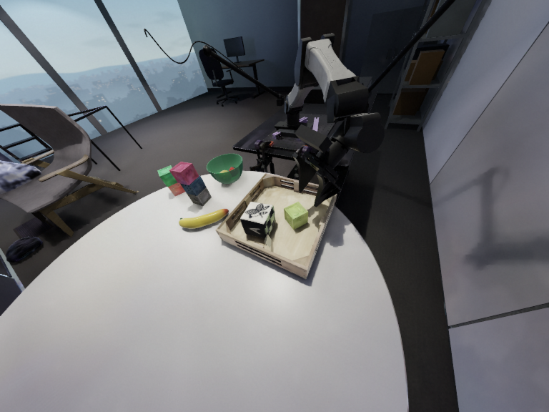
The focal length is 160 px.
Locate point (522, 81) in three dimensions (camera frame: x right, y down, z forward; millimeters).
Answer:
(1300, -651, 858)

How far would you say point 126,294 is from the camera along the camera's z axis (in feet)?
1.424

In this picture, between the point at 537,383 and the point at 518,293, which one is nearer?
the point at 537,383

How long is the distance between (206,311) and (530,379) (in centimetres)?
98.9

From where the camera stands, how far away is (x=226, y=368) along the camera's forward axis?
1.027ft

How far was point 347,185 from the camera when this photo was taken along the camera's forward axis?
1697 mm

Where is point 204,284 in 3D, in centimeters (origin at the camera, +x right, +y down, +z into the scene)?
(-18.2, 20.5, 42.8)

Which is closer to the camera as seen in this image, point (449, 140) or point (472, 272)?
point (472, 272)

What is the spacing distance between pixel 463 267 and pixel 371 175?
1102mm

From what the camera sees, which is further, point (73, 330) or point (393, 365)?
point (73, 330)

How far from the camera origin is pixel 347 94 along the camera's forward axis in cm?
34.1

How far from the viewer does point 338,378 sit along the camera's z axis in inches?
11.32

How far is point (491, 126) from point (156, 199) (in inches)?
74.13

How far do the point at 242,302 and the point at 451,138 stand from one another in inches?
81.44

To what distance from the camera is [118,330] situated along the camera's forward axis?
0.378 meters

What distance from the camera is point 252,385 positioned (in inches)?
11.54

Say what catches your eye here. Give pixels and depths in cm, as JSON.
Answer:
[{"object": "toy banana", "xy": [199, 219], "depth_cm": 54.0}, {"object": "green bowl", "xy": [219, 162], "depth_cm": 73.9}, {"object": "dark blue block", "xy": [196, 187], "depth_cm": 59.1}, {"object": "lime green block", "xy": [293, 210], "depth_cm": 49.5}, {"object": "magenta block", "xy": [188, 172], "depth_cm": 54.7}]

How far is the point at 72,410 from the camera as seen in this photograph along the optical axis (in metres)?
0.298
